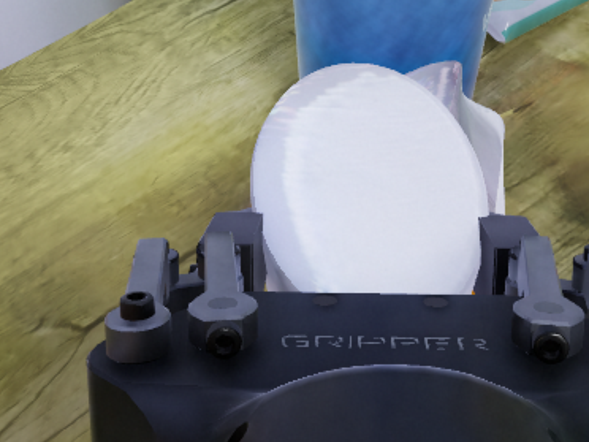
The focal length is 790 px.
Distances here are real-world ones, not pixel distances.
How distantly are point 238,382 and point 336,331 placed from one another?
0.072 feet

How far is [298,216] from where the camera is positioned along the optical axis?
20.2cm

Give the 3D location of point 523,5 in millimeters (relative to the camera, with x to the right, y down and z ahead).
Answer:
(149, -139, 490)

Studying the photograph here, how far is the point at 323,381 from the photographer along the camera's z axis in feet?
0.318

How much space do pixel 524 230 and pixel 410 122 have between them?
0.045 meters

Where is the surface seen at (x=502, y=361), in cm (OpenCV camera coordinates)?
(3.2, 2.1, 12.3)

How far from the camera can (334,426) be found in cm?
8.7

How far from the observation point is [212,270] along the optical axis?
14.3 centimetres

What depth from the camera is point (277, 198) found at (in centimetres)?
20.5

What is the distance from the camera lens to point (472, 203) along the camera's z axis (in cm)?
20.1

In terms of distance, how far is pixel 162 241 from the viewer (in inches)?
6.19

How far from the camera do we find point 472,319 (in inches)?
5.41

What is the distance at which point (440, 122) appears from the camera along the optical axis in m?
0.214

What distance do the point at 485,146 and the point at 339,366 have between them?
0.136m

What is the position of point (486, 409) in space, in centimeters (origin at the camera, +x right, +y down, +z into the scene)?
(2.2, 2.1, 9.1)

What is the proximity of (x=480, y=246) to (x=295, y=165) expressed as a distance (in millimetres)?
52

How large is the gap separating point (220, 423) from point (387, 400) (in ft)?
0.093
